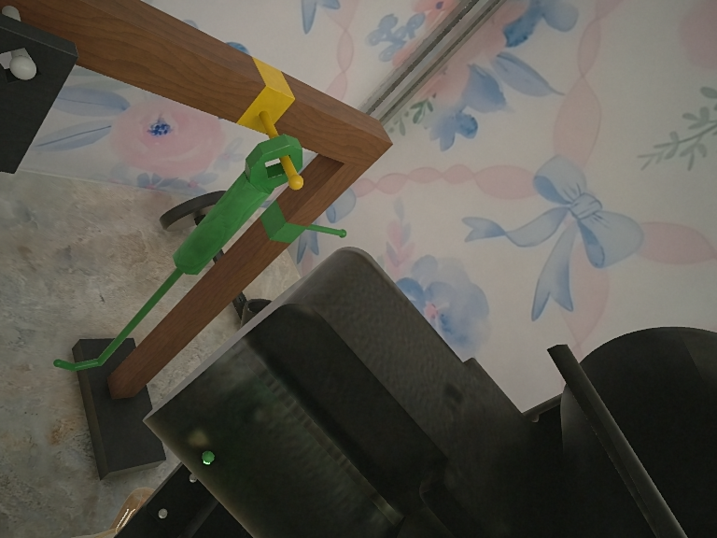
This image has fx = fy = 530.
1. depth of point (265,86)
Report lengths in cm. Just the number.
23.3
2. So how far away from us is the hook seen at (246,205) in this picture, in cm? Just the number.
24.3
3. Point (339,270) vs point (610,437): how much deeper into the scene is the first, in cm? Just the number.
5.1
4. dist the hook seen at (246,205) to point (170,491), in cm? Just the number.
12.7
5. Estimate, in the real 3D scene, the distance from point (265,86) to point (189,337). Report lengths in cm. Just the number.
24.2
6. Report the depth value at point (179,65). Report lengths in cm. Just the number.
20.6
